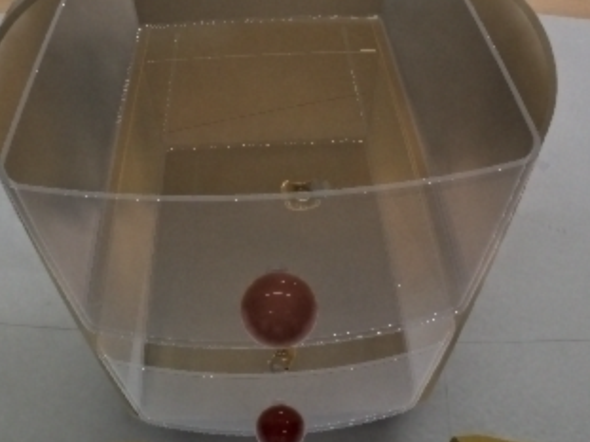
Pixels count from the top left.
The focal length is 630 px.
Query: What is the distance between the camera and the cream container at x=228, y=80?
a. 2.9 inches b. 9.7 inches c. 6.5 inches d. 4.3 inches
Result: b.
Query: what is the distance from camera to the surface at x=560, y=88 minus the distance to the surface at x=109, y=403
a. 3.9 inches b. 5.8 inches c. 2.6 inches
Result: b.
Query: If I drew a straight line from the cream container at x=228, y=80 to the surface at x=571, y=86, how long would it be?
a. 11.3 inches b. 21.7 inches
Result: a.
